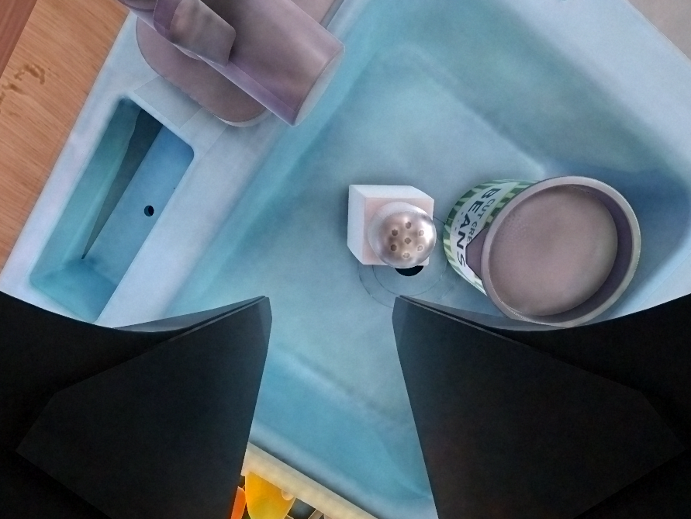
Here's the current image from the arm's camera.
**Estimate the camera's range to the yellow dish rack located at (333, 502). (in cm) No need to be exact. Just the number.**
17

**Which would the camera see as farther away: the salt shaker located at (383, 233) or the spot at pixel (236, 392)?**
salt shaker located at (383, 233)

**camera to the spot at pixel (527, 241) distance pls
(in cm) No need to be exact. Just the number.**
16

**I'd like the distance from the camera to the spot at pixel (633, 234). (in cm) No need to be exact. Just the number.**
15

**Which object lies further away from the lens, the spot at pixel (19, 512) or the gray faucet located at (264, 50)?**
gray faucet located at (264, 50)

